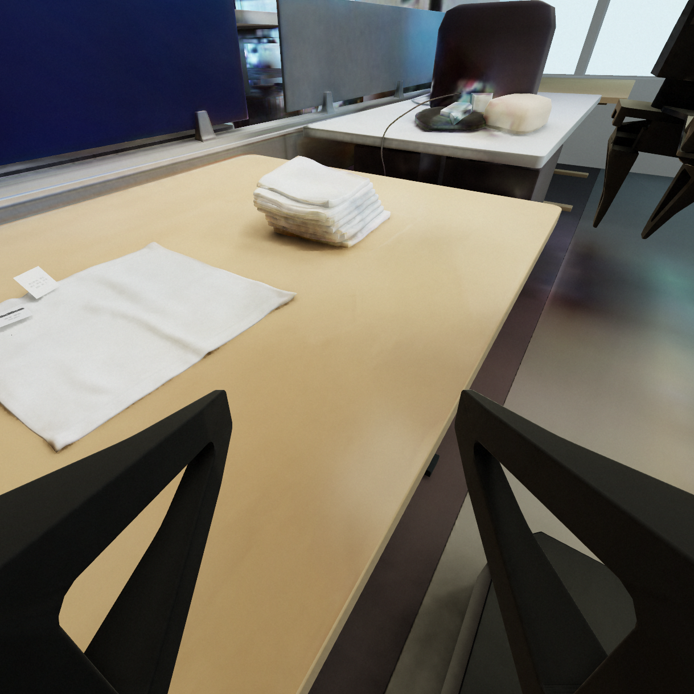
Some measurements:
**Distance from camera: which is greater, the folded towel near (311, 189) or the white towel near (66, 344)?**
the folded towel

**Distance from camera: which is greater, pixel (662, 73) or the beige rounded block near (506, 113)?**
the beige rounded block near (506, 113)

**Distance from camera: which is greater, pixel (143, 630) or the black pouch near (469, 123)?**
the black pouch near (469, 123)

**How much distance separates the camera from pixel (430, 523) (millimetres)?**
978 millimetres

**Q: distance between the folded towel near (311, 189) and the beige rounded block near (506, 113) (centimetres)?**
85.9 centimetres

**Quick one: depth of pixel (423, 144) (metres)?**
1.023 metres

